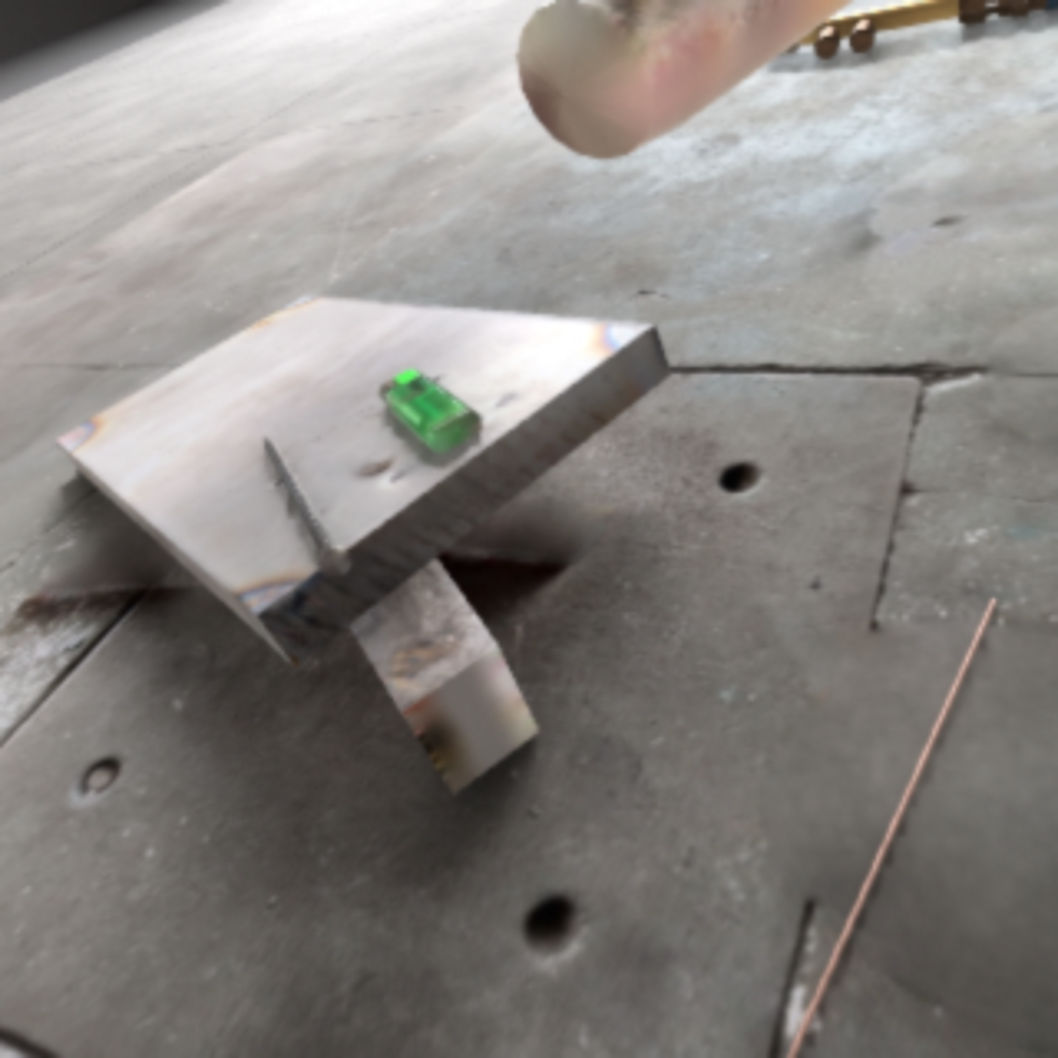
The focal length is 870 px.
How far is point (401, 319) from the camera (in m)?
0.518
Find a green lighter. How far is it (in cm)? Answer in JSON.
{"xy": [451, 411], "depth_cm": 34.7}
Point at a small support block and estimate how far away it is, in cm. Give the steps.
Pixel: (424, 616)
Endpoints: (393, 589), (500, 760)
Span in pixels = √((500 − 393)² + (760 − 589)²) = 202 px
Actual span ≈ 7.4 cm
Distance from the camera = focal length × actual span ÷ span in pixels = 870 × 7.4 ÷ 202 = 31.9 cm
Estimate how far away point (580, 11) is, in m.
0.115
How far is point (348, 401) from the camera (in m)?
0.433
